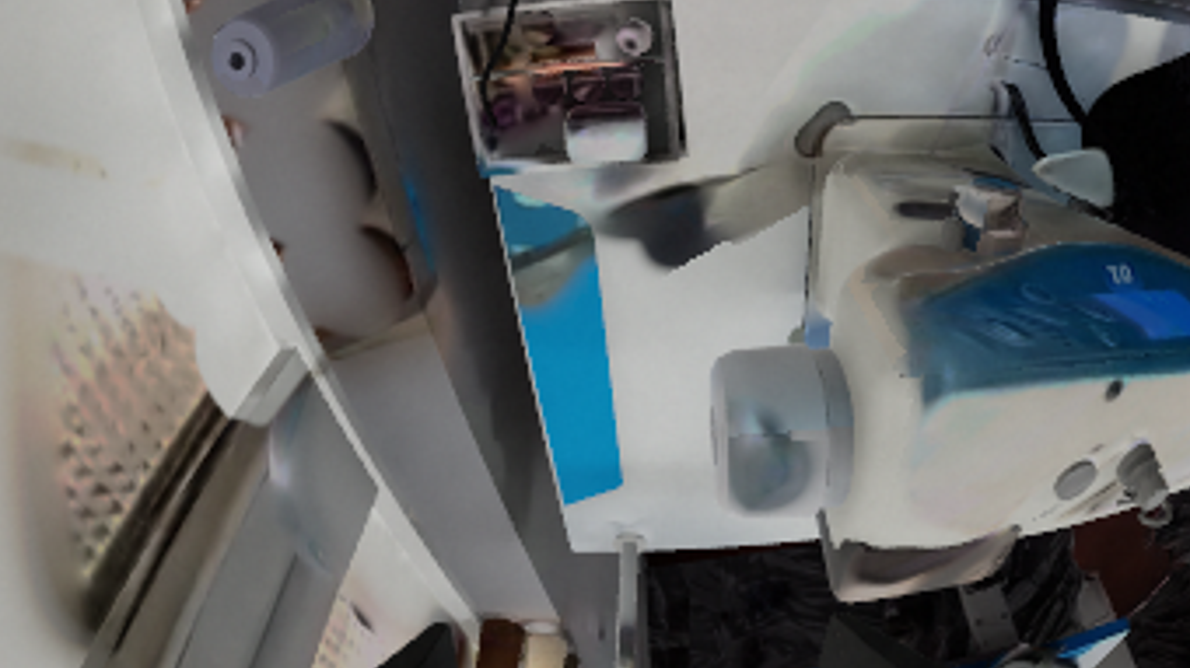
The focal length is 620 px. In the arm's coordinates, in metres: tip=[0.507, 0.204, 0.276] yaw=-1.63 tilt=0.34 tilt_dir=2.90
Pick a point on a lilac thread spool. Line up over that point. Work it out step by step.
Lilac thread spool: pixel (292, 47)
Spot straight below the gripper: (645, 137)
Offset right in the image ≈ -0.165 m
Offset up in the image ≈ 0.076 m
Image right, in the arm's axes = (cos(yaw), sin(yaw)) = (cos(-1.63), sin(-1.63)) = (-0.059, -0.998)
Image up, in the arm's axes = (-sin(yaw), cos(yaw)) = (0.998, -0.059)
Move = offset right * image right + offset up * image up = -0.165 * (-0.059, -0.998) + 0.076 * (0.998, -0.059) = (0.086, 0.160) m
New position = tip + move = (0.507, 0.204) + (0.086, 0.160) = (0.593, 0.364) m
Distance to move = sqrt(0.086^2 + 0.160^2) = 0.182 m
Already lined up (within 0.02 m)? 0.182 >= 0.02, so no
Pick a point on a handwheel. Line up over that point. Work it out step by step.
Handwheel: pixel (771, 393)
Spot straight below the gripper: (645, 137)
Offset right in the image ≈ 0.052 m
Offset up in the image ≈ -0.046 m
Image right, in the arm's axes = (cos(yaw), sin(yaw)) = (cos(-1.63), sin(-1.63)) = (-0.059, -0.998)
Image up, in the arm's axes = (-sin(yaw), cos(yaw)) = (0.998, -0.059)
Move = offset right * image right + offset up * image up = 0.052 * (-0.059, -0.998) + (-0.046) * (0.998, -0.059) = (-0.049, -0.049) m
New position = tip + move = (0.507, 0.204) + (-0.049, -0.049) = (0.458, 0.155) m
Distance to move = sqrt((-0.049)^2 + (-0.049)^2) = 0.069 m
Already lined up (within 0.02 m)? 0.069 >= 0.02, so no
